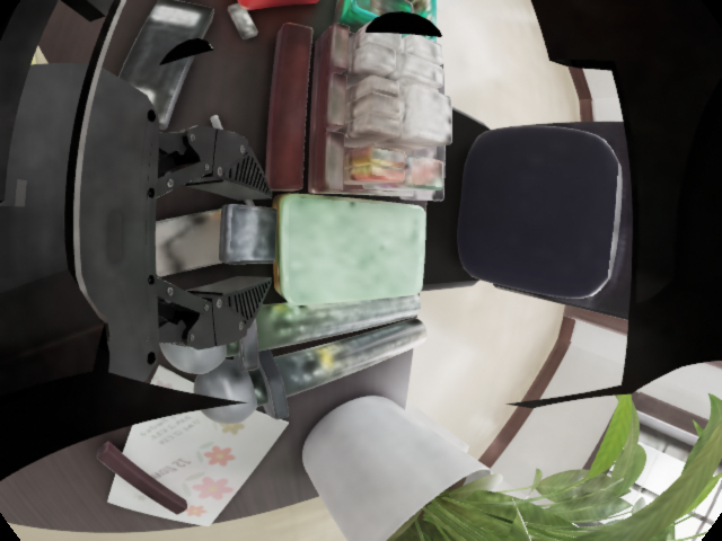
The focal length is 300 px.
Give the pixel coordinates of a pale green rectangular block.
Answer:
[318, 272]

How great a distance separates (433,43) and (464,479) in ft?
1.429

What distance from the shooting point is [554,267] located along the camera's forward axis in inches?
19.83

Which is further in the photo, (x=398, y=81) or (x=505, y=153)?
(x=505, y=153)

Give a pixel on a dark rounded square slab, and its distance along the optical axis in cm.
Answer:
(527, 204), 52.5 cm

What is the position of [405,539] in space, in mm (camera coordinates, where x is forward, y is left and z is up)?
(213, -45, -271)

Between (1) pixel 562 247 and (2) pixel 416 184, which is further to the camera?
(1) pixel 562 247

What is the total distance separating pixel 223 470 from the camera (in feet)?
0.812

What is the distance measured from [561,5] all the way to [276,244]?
0.233m

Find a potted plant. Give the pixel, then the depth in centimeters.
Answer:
[402,482], 20.0 centimeters

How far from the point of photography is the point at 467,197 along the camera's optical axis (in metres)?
0.646

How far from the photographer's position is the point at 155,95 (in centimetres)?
15.2

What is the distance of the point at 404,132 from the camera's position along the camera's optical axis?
0.205 meters

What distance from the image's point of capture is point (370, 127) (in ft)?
0.628

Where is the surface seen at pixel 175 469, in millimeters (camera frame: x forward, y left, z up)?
(218, 190, -204)

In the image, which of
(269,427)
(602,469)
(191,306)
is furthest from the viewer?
(269,427)

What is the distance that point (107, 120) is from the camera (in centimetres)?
4.6

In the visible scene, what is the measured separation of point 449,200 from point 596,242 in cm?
35.0

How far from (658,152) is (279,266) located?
23.5 cm

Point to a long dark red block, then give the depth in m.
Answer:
[285, 114], 0.202 m

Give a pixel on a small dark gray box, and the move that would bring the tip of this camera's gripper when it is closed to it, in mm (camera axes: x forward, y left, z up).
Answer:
(249, 233), offset (3, 6, 3)

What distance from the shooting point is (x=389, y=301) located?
283mm
